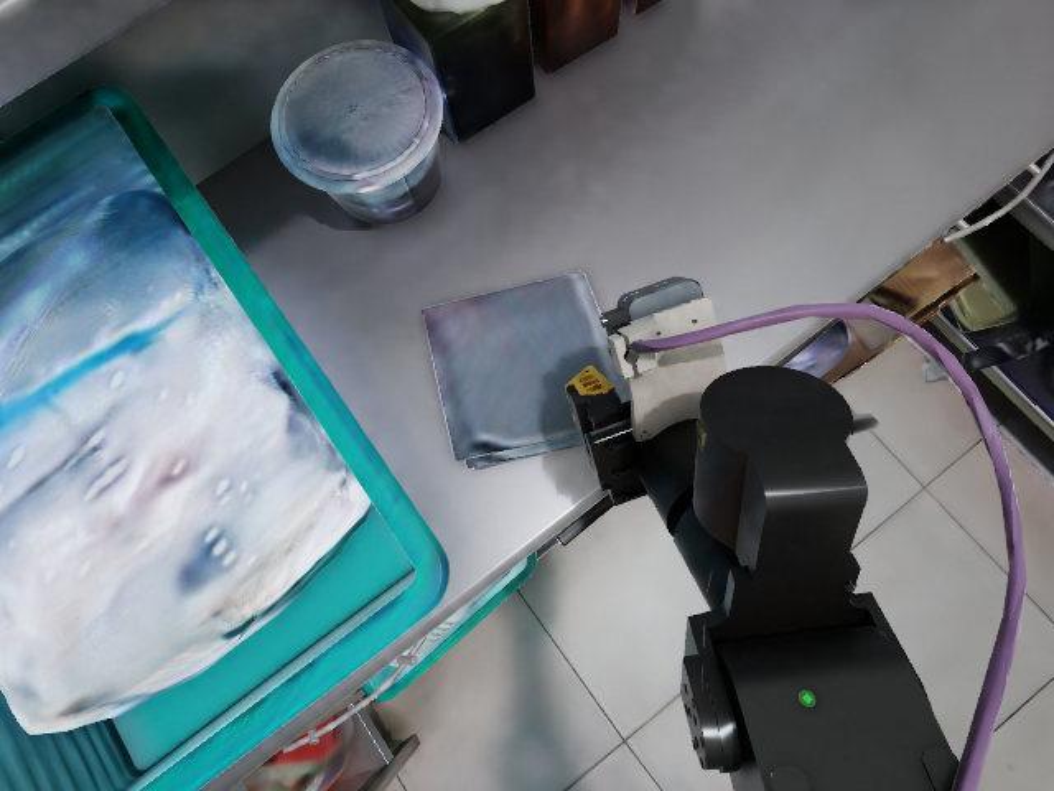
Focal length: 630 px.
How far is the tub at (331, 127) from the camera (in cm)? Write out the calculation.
True size ≈ 13.6 cm
Opposite edges: (272, 129), (437, 133)
Apparent size = √((437 − 272)² + (133 − 129)²) = 165 px
Distance from the camera = focal length × true size ÷ apparent size = 630 × 13.6 ÷ 165 = 51.9 cm
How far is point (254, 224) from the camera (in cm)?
58.8
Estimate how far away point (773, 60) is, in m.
0.600
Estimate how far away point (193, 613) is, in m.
0.411
